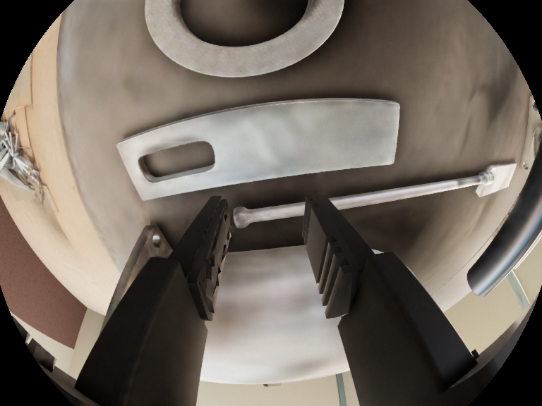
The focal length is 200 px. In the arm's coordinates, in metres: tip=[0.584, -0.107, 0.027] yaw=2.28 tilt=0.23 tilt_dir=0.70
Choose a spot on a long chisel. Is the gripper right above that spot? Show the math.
Long chisel: at (487, 177)
Spot straight below the gripper: (266, 164)
Error right in the picture ≈ 0.207 m
Error up in the picture ≈ 0.005 m, ignoring height (the point only appears below the landing spot because of the viewpoint)
Picture right, in the arm's axes = (cos(yaw), sin(yaw)) = (cos(2.28), sin(2.28)) = (-0.651, 0.759)
Picture up, in the arm's axes = (-sin(yaw), cos(yaw)) = (-0.759, -0.651)
Move = error right × picture right + error up × picture up = 0.207 × (-0.651, 0.759) + 0.005 × (-0.759, -0.651) = (-0.139, 0.154) m
Goal = tip + move = (0.584, -0.107) + (-0.139, 0.154) = (0.445, 0.047) m
Length of the move = √((-0.139)² + 0.154²) = 0.207 m
Lined up (within 0.02 m)? 0.207 ≥ 0.02, so no
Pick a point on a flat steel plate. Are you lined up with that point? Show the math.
Flat steel plate: at (353, 125)
Spot straight below the gripper: (266, 164)
Error right in the picture ≈ 0.044 m
Error up in the picture ≈ 0.024 m
Picture right, in the arm's axes = (cos(yaw), sin(yaw)) = (cos(2.28), sin(2.28)) = (-0.651, 0.759)
Picture up, in the arm's axes = (-sin(yaw), cos(yaw)) = (-0.759, -0.651)
Move = error right × picture right + error up × picture up = 0.044 × (-0.651, 0.759) + 0.024 × (-0.759, -0.651) = (-0.047, 0.018) m
Goal = tip + move = (0.584, -0.107) + (-0.047, 0.018) = (0.537, -0.089) m
Length of the move = √((-0.047)² + 0.018²) = 0.050 m
Lined up (within 0.02 m)? 0.050 ≥ 0.02, so no
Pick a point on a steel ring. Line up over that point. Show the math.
Steel ring: at (290, 46)
Spot straight below the gripper: (266, 164)
Error right in the picture ≈ 0.010 m
Error up in the picture ≈ 0.059 m
Picture right, in the arm's axes = (cos(yaw), sin(yaw)) = (cos(2.28), sin(2.28)) = (-0.651, 0.759)
Picture up, in the arm's axes = (-sin(yaw), cos(yaw)) = (-0.759, -0.651)
Move = error right × picture right + error up × picture up = 0.010 × (-0.651, 0.759) + 0.059 × (-0.759, -0.651) = (-0.051, -0.031) m
Goal = tip + move = (0.584, -0.107) + (-0.051, -0.031) = (0.533, -0.138) m
Length of the move = √((-0.051)² + (-0.031)²) = 0.060 m
Lined up before the move (within 0.02 m)? 0.060 ≥ 0.02, so no
